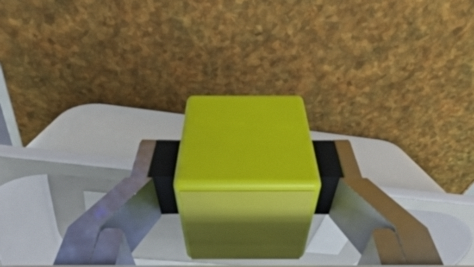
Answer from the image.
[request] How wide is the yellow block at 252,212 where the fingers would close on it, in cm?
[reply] 3.5 cm
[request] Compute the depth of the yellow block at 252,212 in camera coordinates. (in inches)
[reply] 3.7 in
